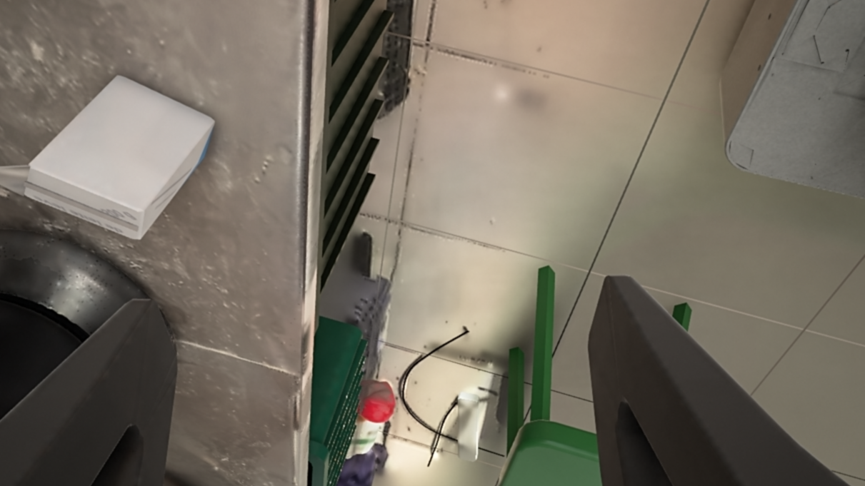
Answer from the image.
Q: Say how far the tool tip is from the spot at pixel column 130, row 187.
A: 31.6 centimetres
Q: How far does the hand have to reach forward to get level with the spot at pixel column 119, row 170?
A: 23.5 centimetres
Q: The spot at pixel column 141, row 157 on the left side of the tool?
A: yep
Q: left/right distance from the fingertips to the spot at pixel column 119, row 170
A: 14.5 centimetres to the left
